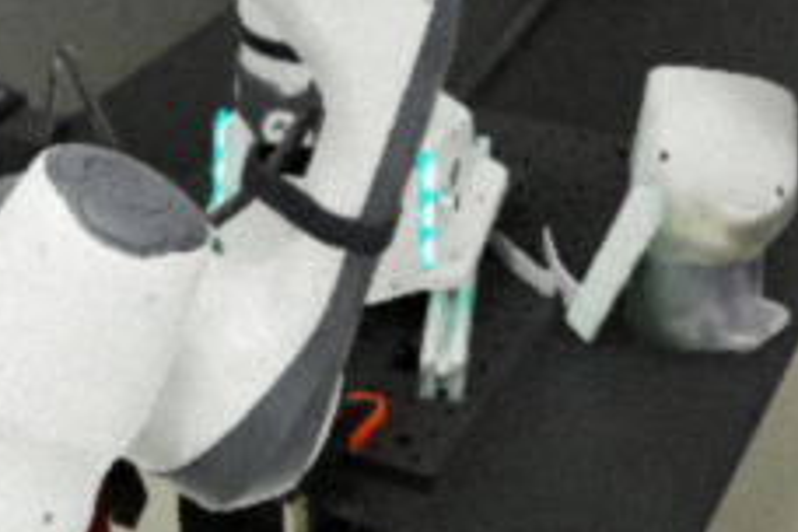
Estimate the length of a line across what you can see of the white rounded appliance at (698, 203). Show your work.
Real size: about 19.7 cm
Edges: (574, 325), (796, 108)
Size in the image = sqrt((796 - 574)^2 + (325 - 108)^2) = 310 px
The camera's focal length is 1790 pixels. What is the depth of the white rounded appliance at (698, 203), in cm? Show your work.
Distance = focal length * real size / size in the image = 1790 * 19.7 / 310 = 113.8 cm
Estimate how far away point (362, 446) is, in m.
1.02
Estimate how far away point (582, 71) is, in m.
1.51
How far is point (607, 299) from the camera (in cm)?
110.2
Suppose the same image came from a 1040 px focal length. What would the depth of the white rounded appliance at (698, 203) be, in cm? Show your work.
Distance = focal length * real size / size in the image = 1040 * 19.7 / 310 = 66.1 cm
